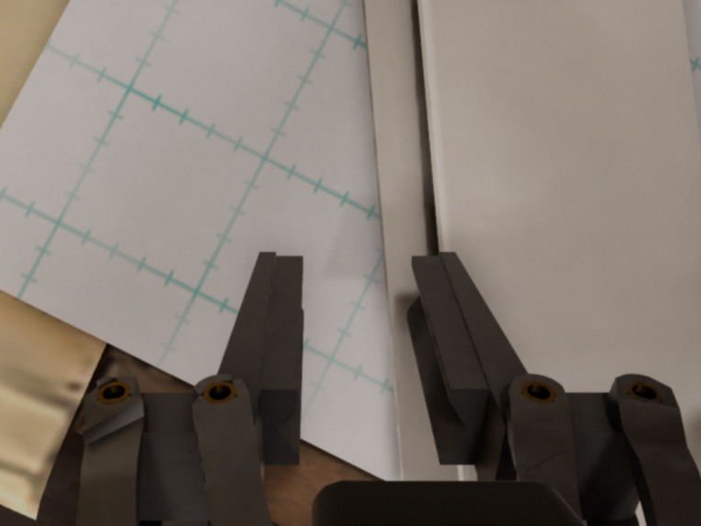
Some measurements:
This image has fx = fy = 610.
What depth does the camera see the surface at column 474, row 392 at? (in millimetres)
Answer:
Approx. 123 millimetres
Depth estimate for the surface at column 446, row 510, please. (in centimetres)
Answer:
Approx. 5.3 centimetres
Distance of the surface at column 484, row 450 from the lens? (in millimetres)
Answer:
Approx. 126 millimetres
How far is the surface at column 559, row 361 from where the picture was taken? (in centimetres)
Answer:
Approx. 18.3 centimetres
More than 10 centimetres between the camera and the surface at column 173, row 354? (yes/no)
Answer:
Yes
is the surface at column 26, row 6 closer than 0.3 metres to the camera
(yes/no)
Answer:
Yes
